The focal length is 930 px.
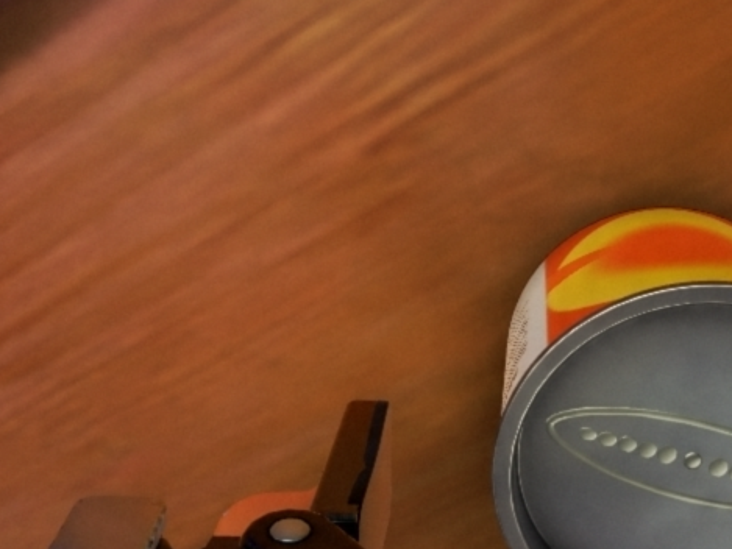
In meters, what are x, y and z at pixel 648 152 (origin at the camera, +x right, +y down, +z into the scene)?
(0.057, -0.025, 0.182)

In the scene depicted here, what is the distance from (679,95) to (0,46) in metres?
0.136

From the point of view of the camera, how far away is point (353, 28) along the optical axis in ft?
0.609

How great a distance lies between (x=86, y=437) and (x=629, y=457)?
13.1 cm

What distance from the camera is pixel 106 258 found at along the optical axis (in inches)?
8.22

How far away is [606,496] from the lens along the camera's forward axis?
0.151m

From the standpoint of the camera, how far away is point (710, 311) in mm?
139

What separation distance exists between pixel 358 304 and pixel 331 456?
0.235 ft

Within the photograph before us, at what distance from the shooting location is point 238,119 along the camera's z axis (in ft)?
0.639

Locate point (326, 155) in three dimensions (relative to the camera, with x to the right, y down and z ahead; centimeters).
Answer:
(-0.7, -2.4, 19.4)

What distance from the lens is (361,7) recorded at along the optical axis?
0.184m

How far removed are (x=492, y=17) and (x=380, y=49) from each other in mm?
23

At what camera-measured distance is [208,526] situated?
22.5 centimetres

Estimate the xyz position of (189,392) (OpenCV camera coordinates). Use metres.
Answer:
(-0.039, 0.027, 0.215)

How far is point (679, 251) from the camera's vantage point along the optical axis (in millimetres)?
151

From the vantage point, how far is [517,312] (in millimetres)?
186
